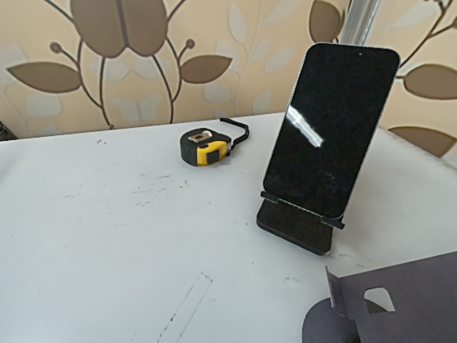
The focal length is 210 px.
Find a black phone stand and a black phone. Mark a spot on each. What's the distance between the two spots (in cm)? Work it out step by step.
Black phone stand: at (286, 222), depth ≈ 21.5 cm
Black phone: at (349, 97), depth ≈ 17.5 cm
Gap in the image plane ≈ 12.4 cm
Depth gap = 21.5 − 17.5 = 4.0 cm
Total distance = √(gap in the image plane² + depth gap²) = √(12.4² + 4.0²) = 13.0 cm
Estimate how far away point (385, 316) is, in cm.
10.7
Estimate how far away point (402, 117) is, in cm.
39.1
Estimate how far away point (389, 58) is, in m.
0.17
